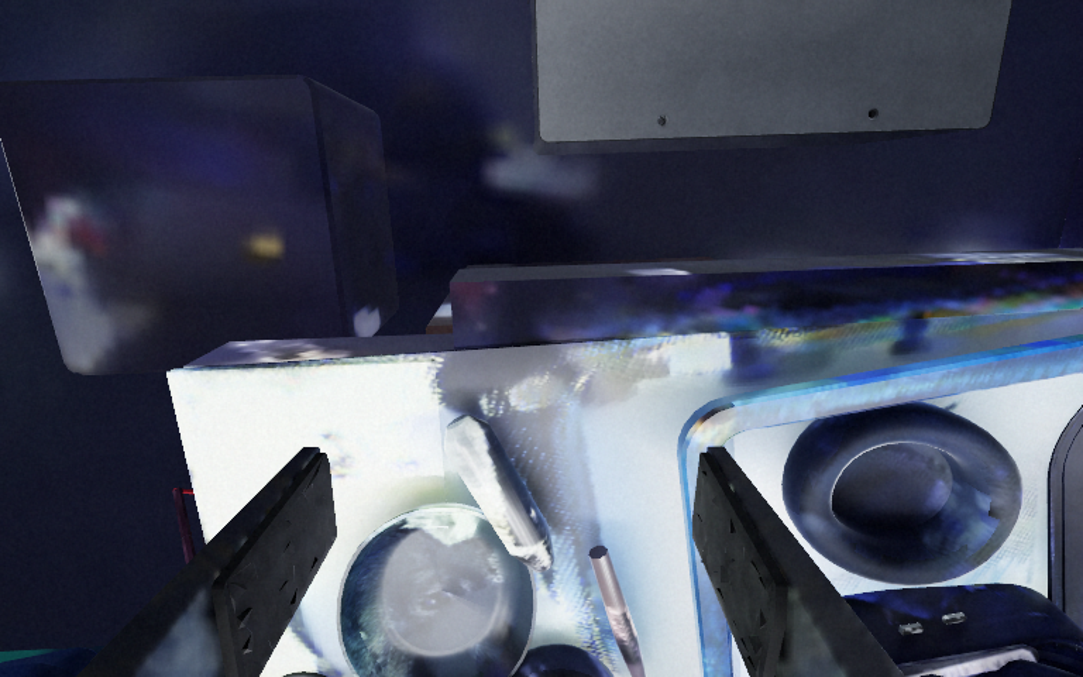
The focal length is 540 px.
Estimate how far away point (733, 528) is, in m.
0.104
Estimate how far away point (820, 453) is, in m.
0.229
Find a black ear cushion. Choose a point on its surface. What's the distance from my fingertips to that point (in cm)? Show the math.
Where the fingertips would meet: at (514, 494), depth ~ 13.1 cm
Black ear cushion: at (915, 494), depth ~ 25.5 cm
Ahead = object depth - fingertip depth = 25.5 - 13.1 = 12.4 cm
Right of the fingertips ~ 18.4 cm
Down from the fingertips ~ 3.6 cm
Straight-line distance = sqrt(ahead**2 + right**2 + down**2) = sqrt(12.4**2 + 18.4**2 + 3.6**2) = 22.5 cm
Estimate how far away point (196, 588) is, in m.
0.084
